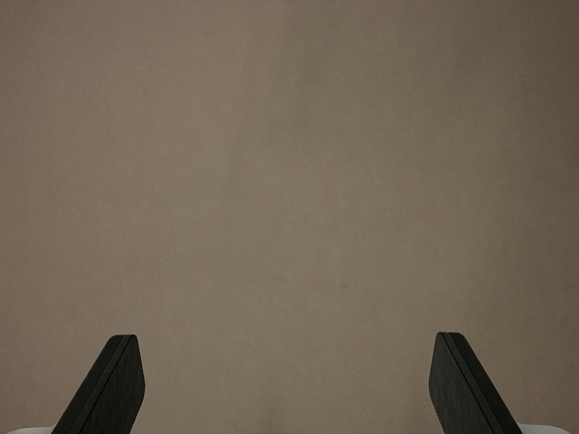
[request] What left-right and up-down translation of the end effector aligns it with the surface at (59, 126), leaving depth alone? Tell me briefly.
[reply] 13.9 cm to the left and 3.4 cm up.
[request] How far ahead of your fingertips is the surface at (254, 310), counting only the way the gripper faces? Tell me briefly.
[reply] Roughly 11.7 cm.
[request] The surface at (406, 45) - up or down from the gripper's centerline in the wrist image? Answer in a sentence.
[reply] I'd say up.
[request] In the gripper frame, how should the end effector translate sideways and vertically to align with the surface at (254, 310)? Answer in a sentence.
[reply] You'd move 2.1 cm to the left and 7.3 cm down.
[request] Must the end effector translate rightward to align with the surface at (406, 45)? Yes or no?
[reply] yes
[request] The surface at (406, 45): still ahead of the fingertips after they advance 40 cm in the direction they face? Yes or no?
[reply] no
